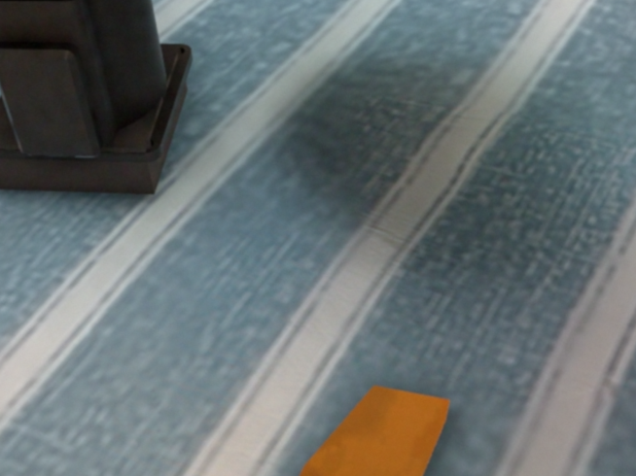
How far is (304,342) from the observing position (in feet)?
0.983

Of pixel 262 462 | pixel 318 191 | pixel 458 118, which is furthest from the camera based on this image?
pixel 458 118

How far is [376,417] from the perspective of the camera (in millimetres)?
274

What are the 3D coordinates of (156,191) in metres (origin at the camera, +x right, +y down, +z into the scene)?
(-0.057, -0.016, 0.352)

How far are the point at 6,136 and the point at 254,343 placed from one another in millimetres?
118

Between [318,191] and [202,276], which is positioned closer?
[202,276]

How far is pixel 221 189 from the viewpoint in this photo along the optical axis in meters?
0.352

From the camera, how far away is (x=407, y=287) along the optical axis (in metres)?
0.314

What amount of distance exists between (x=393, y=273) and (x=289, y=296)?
0.112 feet

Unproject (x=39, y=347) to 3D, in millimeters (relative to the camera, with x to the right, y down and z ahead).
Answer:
(-85, 33, 303)

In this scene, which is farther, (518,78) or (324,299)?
(518,78)

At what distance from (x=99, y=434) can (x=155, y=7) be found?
225 mm

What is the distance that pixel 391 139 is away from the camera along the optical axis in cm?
36.7

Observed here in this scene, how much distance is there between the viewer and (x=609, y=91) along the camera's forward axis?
38.1 centimetres

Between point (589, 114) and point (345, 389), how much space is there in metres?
0.154

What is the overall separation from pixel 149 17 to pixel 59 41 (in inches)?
1.46

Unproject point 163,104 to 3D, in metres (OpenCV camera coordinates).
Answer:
(-0.054, -0.047, 0.354)

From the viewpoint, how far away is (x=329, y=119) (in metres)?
0.377

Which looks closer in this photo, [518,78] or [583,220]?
[583,220]

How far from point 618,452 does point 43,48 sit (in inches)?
8.07

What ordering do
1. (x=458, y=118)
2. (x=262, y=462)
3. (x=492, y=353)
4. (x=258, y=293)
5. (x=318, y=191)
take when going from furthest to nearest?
(x=458, y=118)
(x=318, y=191)
(x=258, y=293)
(x=492, y=353)
(x=262, y=462)

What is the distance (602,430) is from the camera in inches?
10.72

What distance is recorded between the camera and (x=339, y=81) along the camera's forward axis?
394mm
